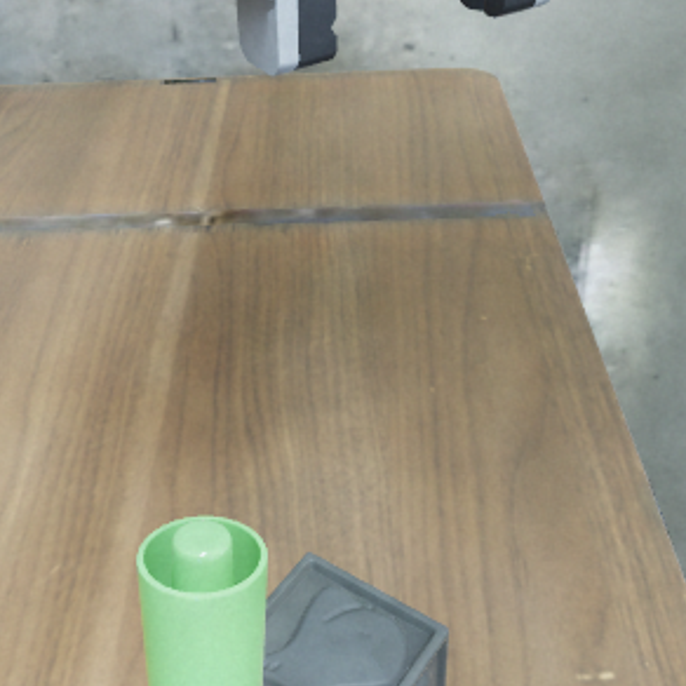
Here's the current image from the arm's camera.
**Question:** From where the camera is, is point [391, 240] the more distant one compared to point [565, 445]? Yes or no?
**Answer:** yes

**Question:** Please tell me the depth of the green marker cap seen at [207, 569] as seen from the camera.
**Answer:** 13.3 cm

**Question:** Camera-to-point [607, 76] range?
**Answer:** 82.1 cm

**Question:** Work out how far point [494, 661] is from the camera's viewpoint.
**Answer:** 38.4 cm

